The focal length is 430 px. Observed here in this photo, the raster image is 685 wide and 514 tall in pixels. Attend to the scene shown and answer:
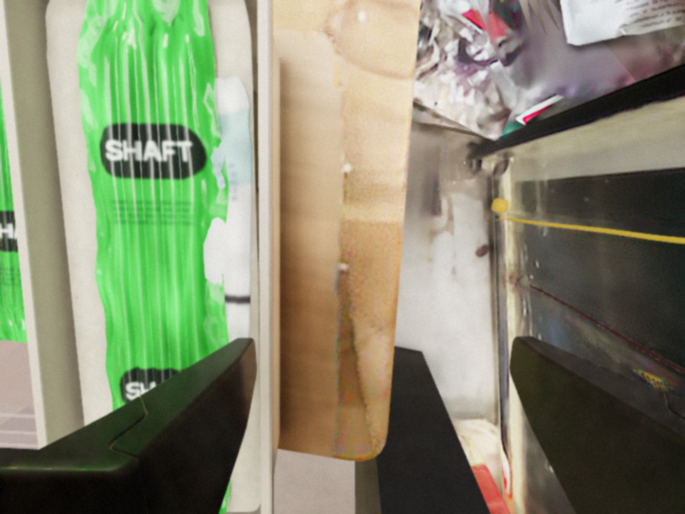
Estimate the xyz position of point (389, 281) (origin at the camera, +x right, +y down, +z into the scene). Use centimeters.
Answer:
(3.1, 1.6, 28.1)

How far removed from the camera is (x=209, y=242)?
0.20 m

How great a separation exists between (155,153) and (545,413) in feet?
0.59

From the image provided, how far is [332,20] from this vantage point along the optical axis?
255 millimetres

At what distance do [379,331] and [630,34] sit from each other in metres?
0.70

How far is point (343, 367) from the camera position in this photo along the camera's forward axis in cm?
29.2

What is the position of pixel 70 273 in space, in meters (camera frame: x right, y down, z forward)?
(-0.134, 0.008, 0.211)

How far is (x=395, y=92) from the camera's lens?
0.26 meters

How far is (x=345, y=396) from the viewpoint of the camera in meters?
0.29

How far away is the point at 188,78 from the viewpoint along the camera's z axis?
0.612ft

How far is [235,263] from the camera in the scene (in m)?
0.20

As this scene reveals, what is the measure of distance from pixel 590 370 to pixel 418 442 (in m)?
0.63

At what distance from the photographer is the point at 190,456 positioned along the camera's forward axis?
7.0 cm

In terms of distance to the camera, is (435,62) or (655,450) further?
(435,62)

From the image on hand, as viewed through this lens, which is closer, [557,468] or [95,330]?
[557,468]

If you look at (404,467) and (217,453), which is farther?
(404,467)

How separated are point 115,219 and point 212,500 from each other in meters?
0.15
